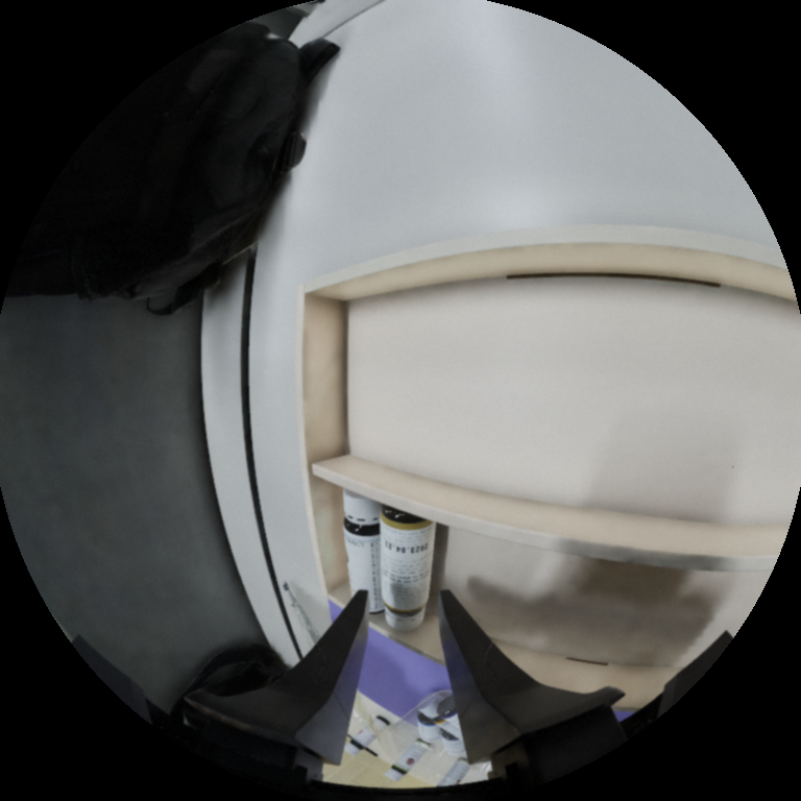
(1) How far is the point at (265, 483) displaced sideways from the gripper fingers (cm)? Round it. Say it as you would aloud.
Solution: Twelve centimetres to the left
(2) How far off is the point at (265, 483) from whoever took this picture (cm)? Round it. Say it as you would aloud.
Solution: Twenty-three centimetres
(3) How long is a straight line from the fingertips to the point at (129, 313) (cm)? Round it. Say it as you would aloud.
Solution: Forty-one centimetres
